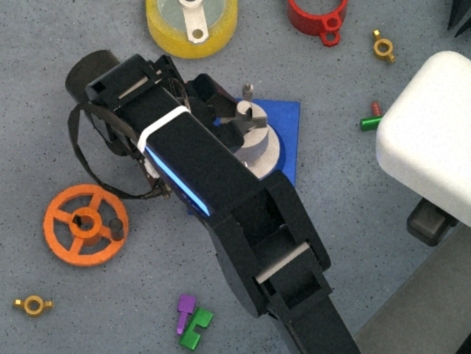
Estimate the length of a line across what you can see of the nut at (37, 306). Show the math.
Physical size ≈ 4.4 cm
Endpoints: (15, 306), (53, 306)
Apparent size = 53 - 15 = 38 px
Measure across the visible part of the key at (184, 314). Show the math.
Physical size ≈ 4.7 cm
Endpoints: (179, 335), (189, 295)
Apparent size = √((189 - 179)² + (335 - 295)²) = 41 px
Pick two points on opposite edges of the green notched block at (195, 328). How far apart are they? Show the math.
Physical size ≈ 4.8 cm
Endpoints: (185, 348), (205, 310)
Apparent size = √((205 - 185)² + (348 - 310)²) = 43 px
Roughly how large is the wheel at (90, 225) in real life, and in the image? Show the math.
Physical size ≈ 9.6 cm
Endpoints: (43, 225), (128, 225)
Apparent size = 128 - 43 = 85 px
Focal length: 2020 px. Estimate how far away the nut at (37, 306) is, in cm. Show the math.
Distance = focal length × physical size / apparent size = 2020 × 4.4 / 38 = 233.9 cm
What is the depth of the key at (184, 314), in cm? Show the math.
Distance = focal length × physical size / apparent size = 2020 × 4.7 / 41 = 231.6 cm
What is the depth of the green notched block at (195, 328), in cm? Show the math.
Distance = focal length × physical size / apparent size = 2020 × 4.8 / 43 = 225.5 cm
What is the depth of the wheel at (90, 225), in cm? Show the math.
Distance = focal length × physical size / apparent size = 2020 × 9.6 / 85 = 228.1 cm
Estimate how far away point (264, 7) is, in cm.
240.4
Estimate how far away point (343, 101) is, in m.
2.356
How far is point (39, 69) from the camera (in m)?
2.386
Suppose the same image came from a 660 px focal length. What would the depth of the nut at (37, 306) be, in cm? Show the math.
Distance = focal length × physical size / apparent size = 660 × 4.4 / 38 = 76.4 cm
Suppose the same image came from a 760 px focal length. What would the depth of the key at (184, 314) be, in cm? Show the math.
Distance = focal length × physical size / apparent size = 760 × 4.7 / 41 = 87.1 cm
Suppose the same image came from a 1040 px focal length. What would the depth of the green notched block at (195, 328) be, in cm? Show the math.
Distance = focal length × physical size / apparent size = 1040 × 4.8 / 43 = 116.1 cm
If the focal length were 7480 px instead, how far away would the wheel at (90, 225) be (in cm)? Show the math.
Distance = focal length × physical size / apparent size = 7480 × 9.6 / 85 = 844.8 cm
